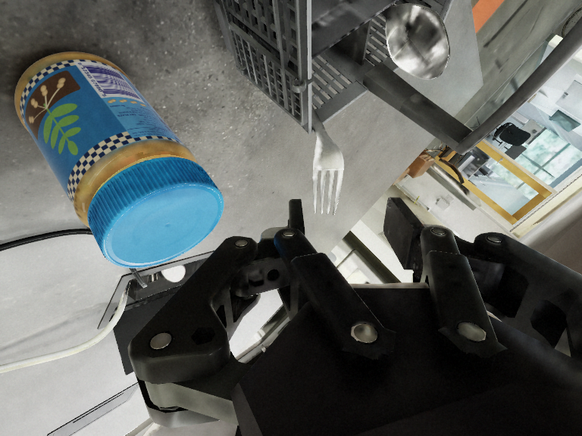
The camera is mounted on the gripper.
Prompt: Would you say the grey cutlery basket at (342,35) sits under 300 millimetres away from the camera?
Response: yes

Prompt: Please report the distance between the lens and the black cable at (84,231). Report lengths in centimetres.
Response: The black cable at (84,231) lies at roughly 31 centimetres from the camera.

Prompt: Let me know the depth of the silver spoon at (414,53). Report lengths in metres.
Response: In this image, the depth of the silver spoon at (414,53) is roughly 0.21 metres.

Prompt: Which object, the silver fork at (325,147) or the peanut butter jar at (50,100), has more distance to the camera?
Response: Measured from the camera, the farther of the silver fork at (325,147) and the peanut butter jar at (50,100) is the silver fork.

